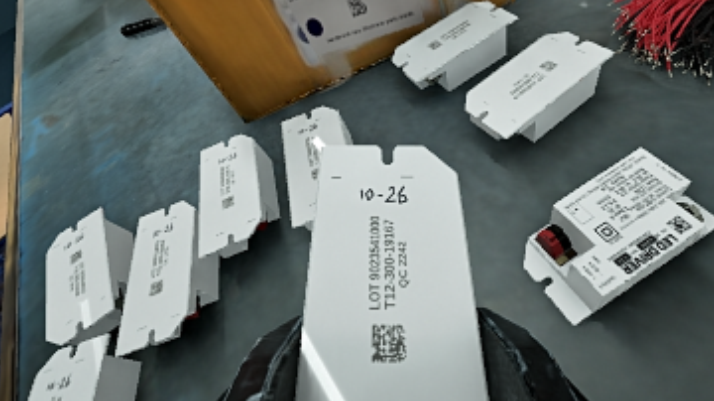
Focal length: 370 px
- So how far away from us is the loose white box located at (478, 38) in this picture? I need it in mm. Tell me briefly.
- Maybe 229 millimetres.
- So how far away from us is the spot at (242, 396) in this picture? I need it in mm. Tell me briefly.
- Maybe 65 millimetres.
- So how far away from us is the spot at (391, 6) in this picture? I need it in mm. Tell me briefly.
- Maybe 250 millimetres.
- So how far away from us is the spot at (463, 32) in this picture? I need it in mm. Tell me briefly.
- Maybe 237 millimetres.
- So how far away from us is the spot at (340, 376) in this picture? I need it in mm. Tell me briefly.
- Maybe 84 millimetres.
- So how far away from us is the spot at (235, 90) in this picture? I need it in mm. Tell me briefly.
- Maybe 275 millimetres.
